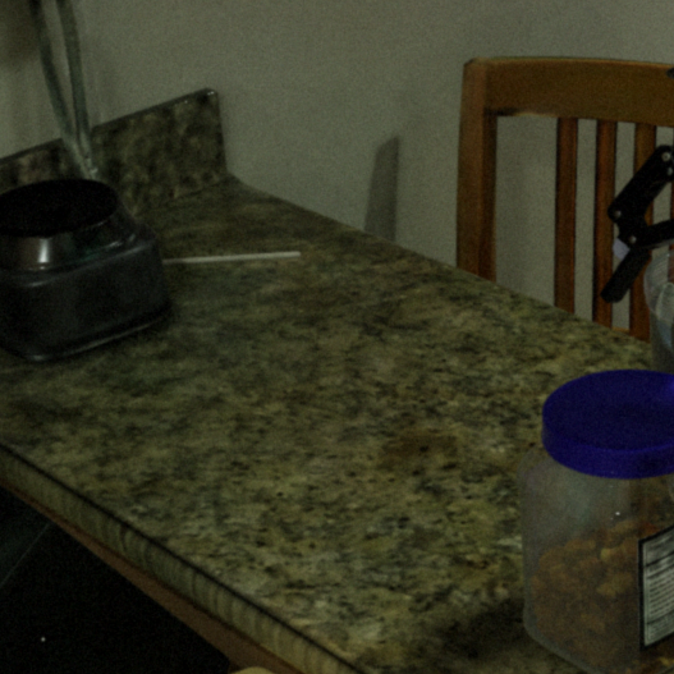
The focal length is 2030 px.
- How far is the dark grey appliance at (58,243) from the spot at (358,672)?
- approximately 0.6 metres
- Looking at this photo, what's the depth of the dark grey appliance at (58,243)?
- approximately 1.8 metres
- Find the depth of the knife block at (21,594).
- approximately 1.4 metres
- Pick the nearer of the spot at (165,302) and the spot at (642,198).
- the spot at (642,198)
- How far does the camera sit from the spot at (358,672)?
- approximately 1.4 metres
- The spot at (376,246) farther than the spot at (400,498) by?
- approximately 0.4 metres
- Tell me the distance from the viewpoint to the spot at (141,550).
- approximately 1.6 metres
